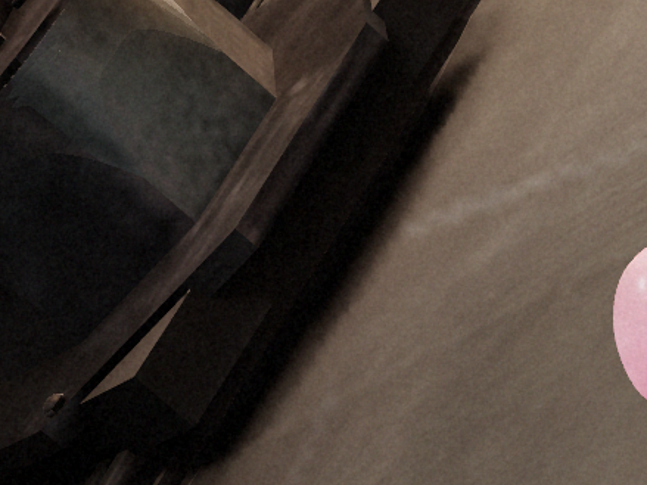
What distance separates the spot at pixel column 487, row 177 from the camera? No need to be exact.
Answer:
107 centimetres
depth of the spot at pixel column 563, row 378
No need to be exact.
Answer:
90 centimetres
Estimate depth: the spot at pixel column 156, row 24. No need to be exact.
Answer:
113 centimetres
